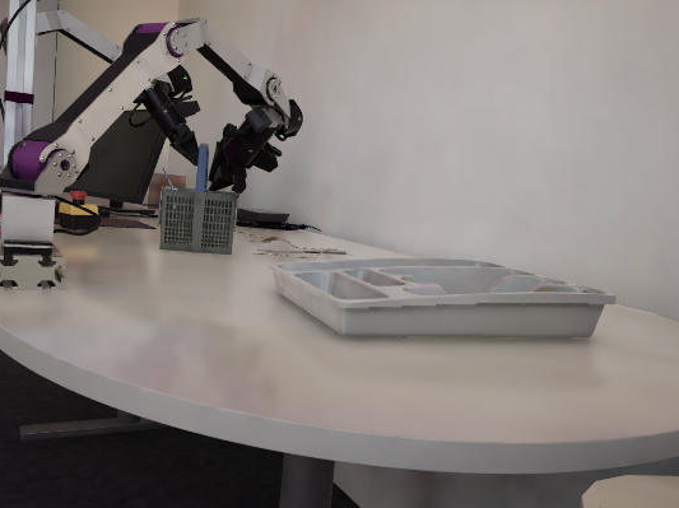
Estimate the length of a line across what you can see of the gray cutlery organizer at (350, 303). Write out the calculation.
Real span ≈ 39.2 cm
Edges: (286, 296), (616, 299)
Apparent span = √((616 − 286)² + (299 − 296)²) = 330 px
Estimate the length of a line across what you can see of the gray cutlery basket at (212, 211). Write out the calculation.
Real span ≈ 21.7 cm
Edges: (194, 252), (204, 142)
Apparent span = √((204 − 194)² + (252 − 142)²) = 110 px
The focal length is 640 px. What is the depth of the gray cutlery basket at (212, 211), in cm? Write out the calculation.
Depth = focal length × real span ÷ apparent span = 640 × 21.7 ÷ 110 = 126.3 cm
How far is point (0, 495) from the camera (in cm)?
169.1
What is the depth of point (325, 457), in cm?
40.6
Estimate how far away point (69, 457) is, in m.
1.949
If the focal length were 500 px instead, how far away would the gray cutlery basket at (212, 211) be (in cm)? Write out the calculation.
Depth = focal length × real span ÷ apparent span = 500 × 21.7 ÷ 110 = 98.6 cm
